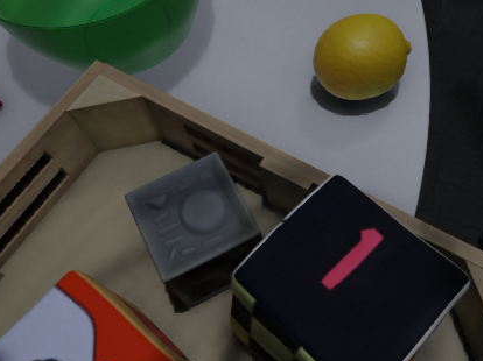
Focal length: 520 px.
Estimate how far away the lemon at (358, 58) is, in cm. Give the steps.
Physical size: about 5.8 cm
Endpoints: (326, 90), (394, 23)
Size in pixels = sqrt((394 - 326)^2 + (90 - 23)^2) = 95 px
Depth = focal length * physical size / size in pixels = 520 * 5.8 / 95 = 31.7 cm
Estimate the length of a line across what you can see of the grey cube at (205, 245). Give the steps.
Physical size: about 7.3 cm
Endpoints: (170, 173), (227, 288)
Size in pixels = sqrt((227 - 170)^2 + (288 - 173)^2) = 128 px
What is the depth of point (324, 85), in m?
0.34
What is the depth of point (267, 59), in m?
0.38
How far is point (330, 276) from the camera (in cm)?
21.4
